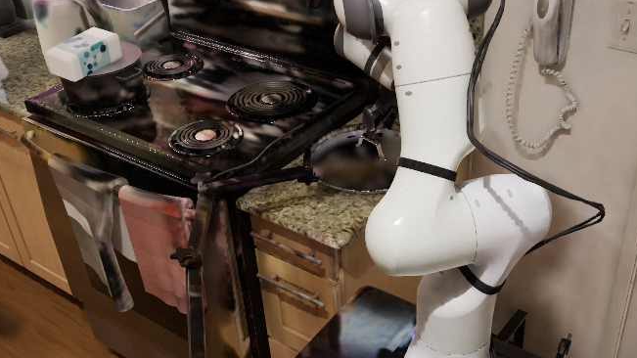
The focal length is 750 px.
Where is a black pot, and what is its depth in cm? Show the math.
Location: (113, 84)
Endpoints: (67, 96), (142, 76)
Size in the image = sqrt((142 - 67)**2 + (96 - 76)**2) = 78 px
True size ~ 19.5 cm
Depth = focal length * true size / size in the image = 750 * 19.5 / 78 = 187.5 cm
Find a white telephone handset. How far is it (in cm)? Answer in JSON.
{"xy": [542, 49], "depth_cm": 164.3}
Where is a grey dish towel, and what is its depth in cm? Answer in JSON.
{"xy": [108, 223], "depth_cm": 176.1}
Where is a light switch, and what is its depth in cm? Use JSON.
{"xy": [620, 41], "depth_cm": 160.1}
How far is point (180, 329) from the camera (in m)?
2.013
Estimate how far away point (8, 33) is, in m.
2.558
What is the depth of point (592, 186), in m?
1.825
